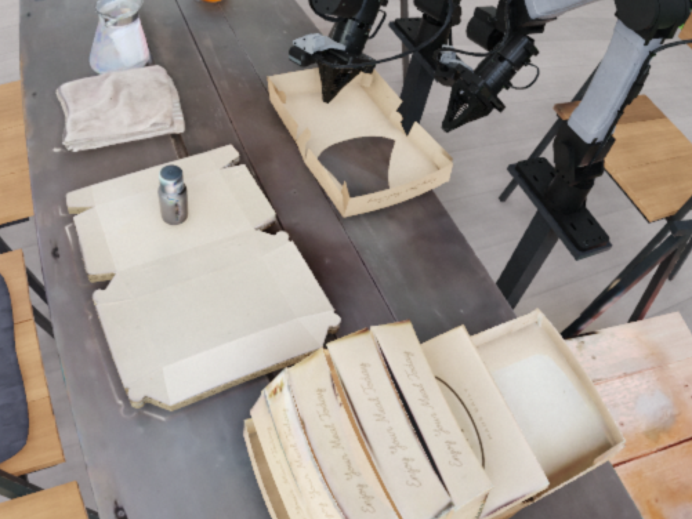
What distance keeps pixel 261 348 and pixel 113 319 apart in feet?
0.620

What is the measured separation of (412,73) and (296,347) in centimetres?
75.4

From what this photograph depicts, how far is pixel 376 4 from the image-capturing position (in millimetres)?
970

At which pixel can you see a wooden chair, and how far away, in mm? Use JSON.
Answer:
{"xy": [688, 498], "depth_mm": 979}

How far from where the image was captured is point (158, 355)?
73.1 centimetres

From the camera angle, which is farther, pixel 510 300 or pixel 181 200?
pixel 510 300

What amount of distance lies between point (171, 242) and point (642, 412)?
889 millimetres

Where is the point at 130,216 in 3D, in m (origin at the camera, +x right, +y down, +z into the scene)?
(-0.302, -0.062, 0.855)

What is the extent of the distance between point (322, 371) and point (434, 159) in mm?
532

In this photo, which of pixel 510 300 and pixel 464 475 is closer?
pixel 464 475

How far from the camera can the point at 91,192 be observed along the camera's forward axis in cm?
86.8

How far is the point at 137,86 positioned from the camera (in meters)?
1.032

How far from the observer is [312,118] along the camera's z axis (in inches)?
41.77

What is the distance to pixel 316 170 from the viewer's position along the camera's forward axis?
0.961 m

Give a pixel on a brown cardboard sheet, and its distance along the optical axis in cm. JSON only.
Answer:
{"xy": [336, 120], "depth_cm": 106.8}

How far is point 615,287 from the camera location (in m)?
1.108

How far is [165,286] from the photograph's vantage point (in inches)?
31.22

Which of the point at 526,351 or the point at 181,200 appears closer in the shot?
the point at 526,351

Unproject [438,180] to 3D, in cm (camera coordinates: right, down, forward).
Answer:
(14.4, -12.5, 97.9)
